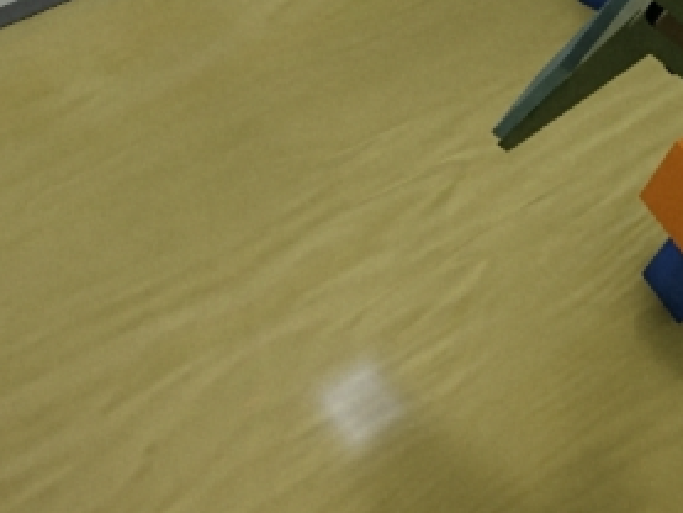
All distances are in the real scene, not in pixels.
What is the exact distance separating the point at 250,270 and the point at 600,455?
189 mm

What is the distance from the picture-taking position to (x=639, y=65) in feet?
1.902

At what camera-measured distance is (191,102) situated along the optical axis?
51.9 cm

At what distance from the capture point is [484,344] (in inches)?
18.20

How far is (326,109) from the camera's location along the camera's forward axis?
52.9 cm

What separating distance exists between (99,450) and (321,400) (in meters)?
0.103

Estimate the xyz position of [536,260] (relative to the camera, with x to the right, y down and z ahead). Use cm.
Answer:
(10.3, 0.1, 49.2)

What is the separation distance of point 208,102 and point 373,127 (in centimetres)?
9.7

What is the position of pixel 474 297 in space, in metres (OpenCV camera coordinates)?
(0.068, 0.020, 0.475)

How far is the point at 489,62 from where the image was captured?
1.853 ft

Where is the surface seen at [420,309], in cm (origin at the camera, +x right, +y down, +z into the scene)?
(3.9, 2.6, 46.8)

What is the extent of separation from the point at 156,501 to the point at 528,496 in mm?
165

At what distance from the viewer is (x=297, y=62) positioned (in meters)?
0.545

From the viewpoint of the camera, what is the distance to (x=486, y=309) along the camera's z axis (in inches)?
18.61

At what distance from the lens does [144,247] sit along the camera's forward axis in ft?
1.527

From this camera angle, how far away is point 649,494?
0.433m
